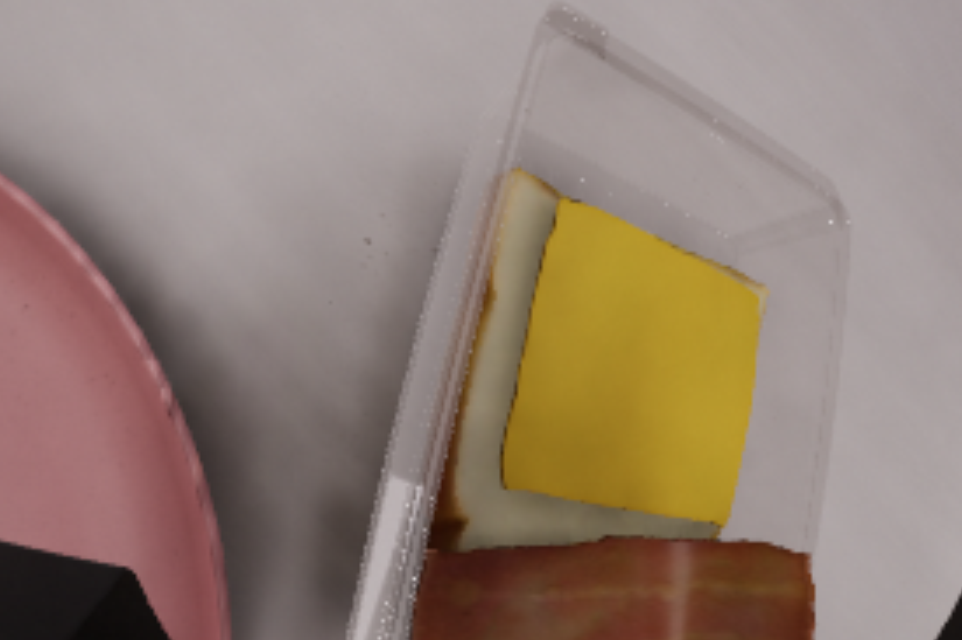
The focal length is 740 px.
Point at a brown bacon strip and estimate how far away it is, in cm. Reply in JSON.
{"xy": [624, 613], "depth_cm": 20.7}
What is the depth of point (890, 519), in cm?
33.4
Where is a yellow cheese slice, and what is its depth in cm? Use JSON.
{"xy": [659, 323], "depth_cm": 22.4}
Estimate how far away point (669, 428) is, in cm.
22.2
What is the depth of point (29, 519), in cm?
13.9
